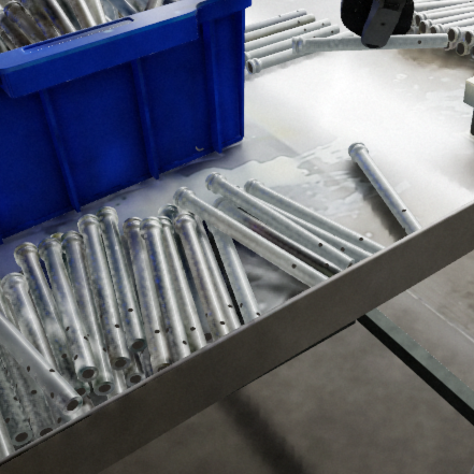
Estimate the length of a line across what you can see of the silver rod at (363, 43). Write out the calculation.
Actual span ≈ 12.7 cm
Edges: (292, 45), (447, 42)
Span in pixels = √((447 − 292)² + (45 − 42)²) = 155 px
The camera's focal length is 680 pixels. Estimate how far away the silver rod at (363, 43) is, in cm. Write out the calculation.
Depth = focal length × actual span / span in pixels = 680 × 12.7 / 155 = 55.7 cm
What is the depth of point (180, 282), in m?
0.411
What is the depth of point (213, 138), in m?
0.552
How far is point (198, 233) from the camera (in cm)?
45.8
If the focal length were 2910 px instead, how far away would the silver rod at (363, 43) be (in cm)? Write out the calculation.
Depth = focal length × actual span / span in pixels = 2910 × 12.7 / 155 = 238.4 cm
